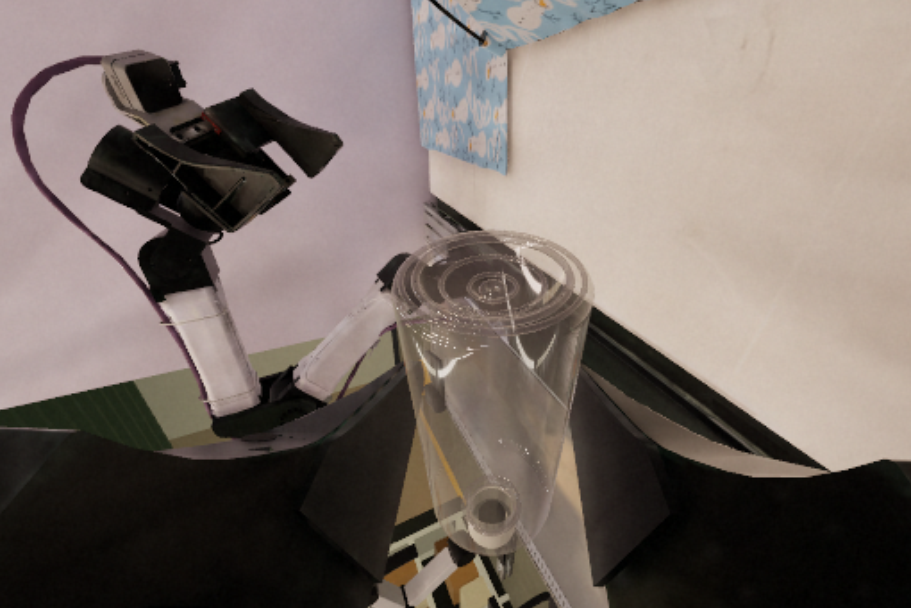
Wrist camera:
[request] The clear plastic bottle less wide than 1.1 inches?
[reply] Nope
